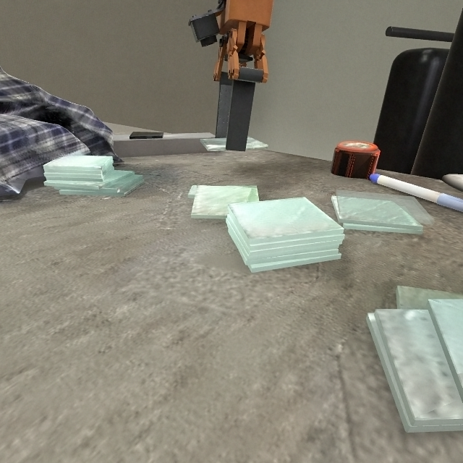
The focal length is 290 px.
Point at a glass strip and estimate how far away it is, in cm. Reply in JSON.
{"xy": [419, 375], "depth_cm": 11.7}
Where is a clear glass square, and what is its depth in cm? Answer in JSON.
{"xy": [374, 207], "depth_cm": 26.9}
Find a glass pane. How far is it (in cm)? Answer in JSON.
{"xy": [113, 176], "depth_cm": 33.3}
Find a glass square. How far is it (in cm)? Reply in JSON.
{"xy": [215, 146], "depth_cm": 32.4}
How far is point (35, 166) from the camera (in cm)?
33.3
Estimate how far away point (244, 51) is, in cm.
29.7
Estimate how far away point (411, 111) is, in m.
1.172
